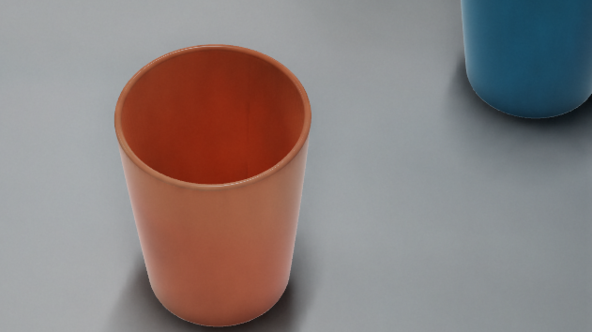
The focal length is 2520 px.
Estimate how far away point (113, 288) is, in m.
0.56
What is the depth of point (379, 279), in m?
0.56
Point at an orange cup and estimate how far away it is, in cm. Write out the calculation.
Position in the image: (235, 195)
Edges: (212, 44), (212, 326)
Apparent size = 326 - 44 = 282 px
Actual size ~ 6.2 cm
Depth = focal length * actual size / apparent size = 2520 * 6.2 / 282 = 55.4 cm
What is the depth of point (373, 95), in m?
0.60
